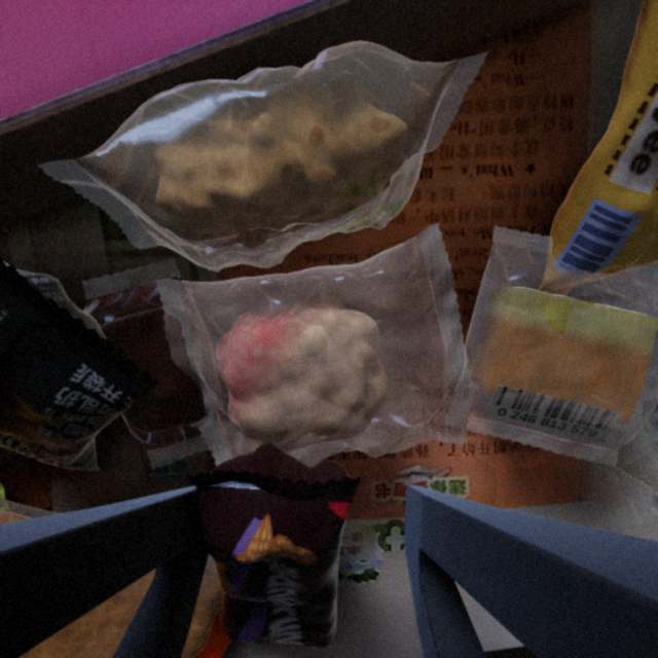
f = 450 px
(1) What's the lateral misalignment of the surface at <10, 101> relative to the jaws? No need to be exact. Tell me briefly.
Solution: Just about 3 inches to the left.
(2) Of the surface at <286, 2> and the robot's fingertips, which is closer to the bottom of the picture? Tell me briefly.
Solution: The robot's fingertips are nearer the bottom of the picture than the surface at <286, 2>.
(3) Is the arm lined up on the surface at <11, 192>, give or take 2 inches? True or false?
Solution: False.
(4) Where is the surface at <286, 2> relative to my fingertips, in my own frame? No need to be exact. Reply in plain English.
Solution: 0 inches to the left, 4 inches up and 1 inch forward to reach the surface at <286, 2>.
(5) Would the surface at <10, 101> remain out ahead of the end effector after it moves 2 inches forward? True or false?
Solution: False.
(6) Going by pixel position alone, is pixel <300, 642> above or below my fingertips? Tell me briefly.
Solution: In the image, pixel <300, 642> is below the fingertips.
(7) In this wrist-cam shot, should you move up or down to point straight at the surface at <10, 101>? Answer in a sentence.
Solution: That's a move up.
